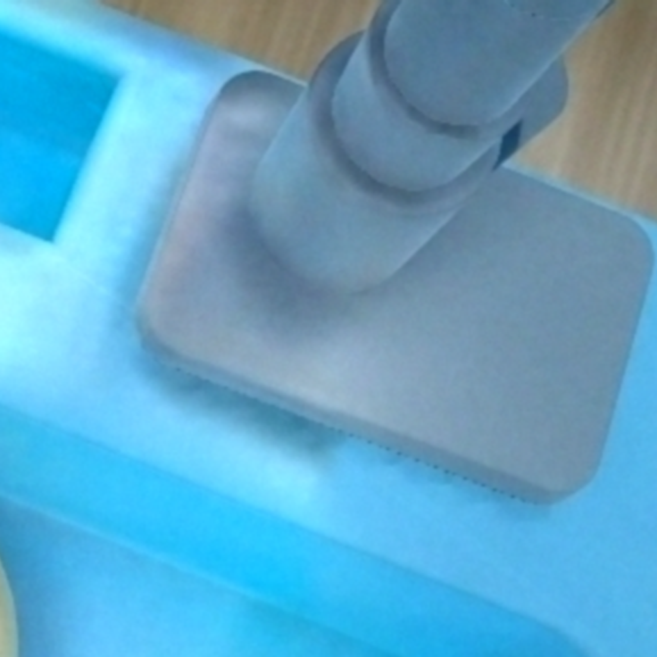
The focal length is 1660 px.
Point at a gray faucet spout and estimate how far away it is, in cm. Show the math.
Location: (385, 169)
Endpoints: (353, 34), (488, 177)
Size in the image = sqrt((488 - 353)^2 + (177 - 34)^2) = 197 px
Physical size: about 2.7 cm
Depth = focal length * physical size / size in the image = 1660 * 2.7 / 197 = 22.8 cm
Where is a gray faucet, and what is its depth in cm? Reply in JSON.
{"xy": [514, 294], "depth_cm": 26.9}
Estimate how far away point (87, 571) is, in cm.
31.3
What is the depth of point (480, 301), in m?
0.267
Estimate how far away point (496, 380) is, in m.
0.265
